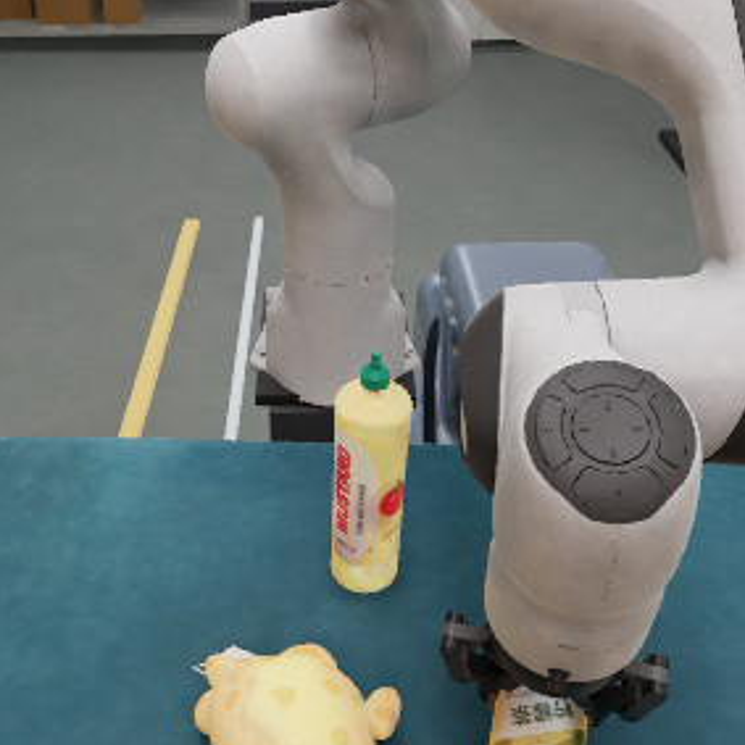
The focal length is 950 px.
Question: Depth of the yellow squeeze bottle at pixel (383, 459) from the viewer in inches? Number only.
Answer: 28.3

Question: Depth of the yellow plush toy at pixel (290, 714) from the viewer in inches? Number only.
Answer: 24.2

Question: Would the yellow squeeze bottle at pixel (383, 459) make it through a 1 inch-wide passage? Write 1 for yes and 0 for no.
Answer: 0

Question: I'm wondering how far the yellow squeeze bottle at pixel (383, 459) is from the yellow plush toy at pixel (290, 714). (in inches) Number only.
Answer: 7.8

